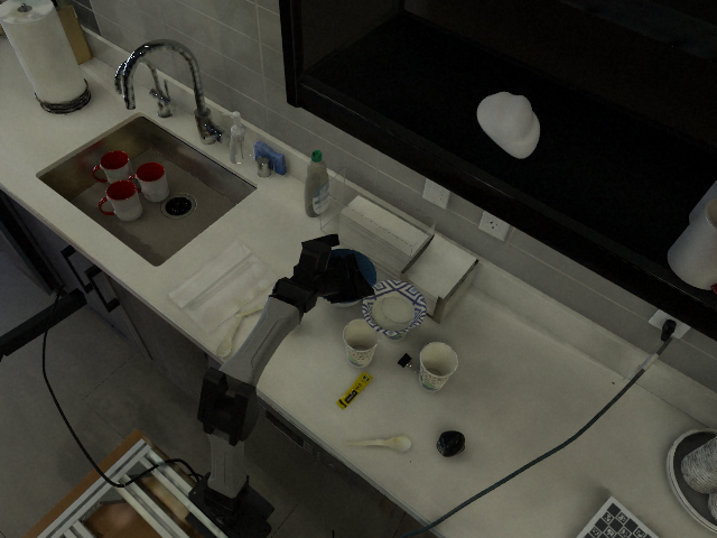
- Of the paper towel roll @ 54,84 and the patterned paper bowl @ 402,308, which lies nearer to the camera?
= patterned paper bowl
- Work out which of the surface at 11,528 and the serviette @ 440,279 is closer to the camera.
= serviette @ 440,279
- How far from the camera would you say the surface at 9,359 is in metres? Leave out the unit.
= 2.26
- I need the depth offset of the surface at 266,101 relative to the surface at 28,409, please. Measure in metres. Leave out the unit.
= -0.53
